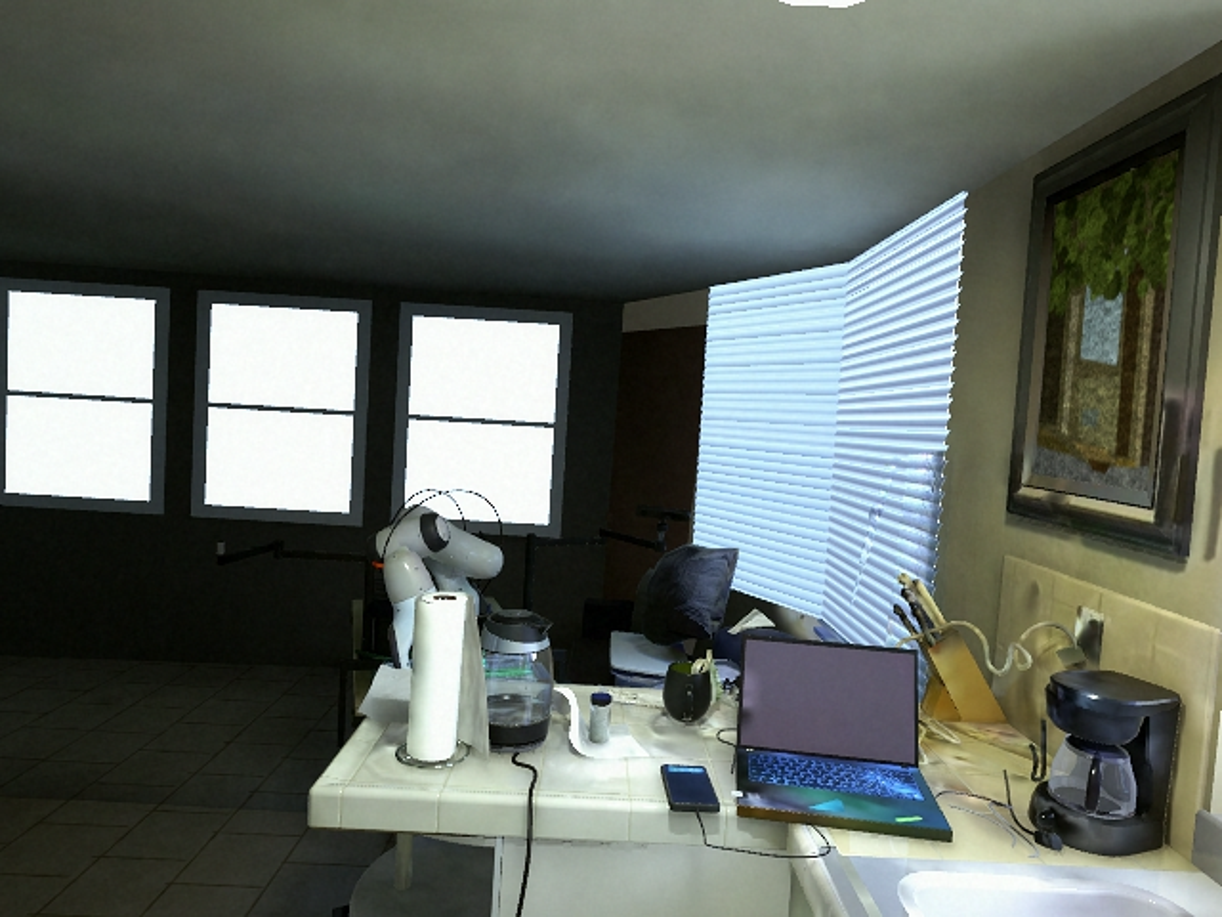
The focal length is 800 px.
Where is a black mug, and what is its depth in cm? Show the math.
Location: (694, 698)
Endpoints: (663, 691), (712, 691)
Size in pixels = 712 - 663 = 49 px
Real size: about 10.1 cm
Depth = focal length * real size / size in pixels = 800 * 10.1 / 49 = 164.9 cm
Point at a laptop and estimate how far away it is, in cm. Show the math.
Location: (808, 759)
Endpoints: (737, 728), (918, 744)
Size in pixels = sqrt((918 - 737)^2 + (744 - 728)^2) = 182 px
Real size: about 32.7 cm
Depth = focal length * real size / size in pixels = 800 * 32.7 / 182 = 143.7 cm
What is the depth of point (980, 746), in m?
1.621
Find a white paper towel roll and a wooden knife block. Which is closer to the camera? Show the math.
White paper towel roll: at (449, 688), depth: about 138.3 cm
Wooden knife block: at (953, 690), depth: about 174.4 cm
Compare the depths: 138.3 < 174.4
Closer to the camera: white paper towel roll
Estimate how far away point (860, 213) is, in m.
2.389
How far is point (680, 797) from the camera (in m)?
1.279
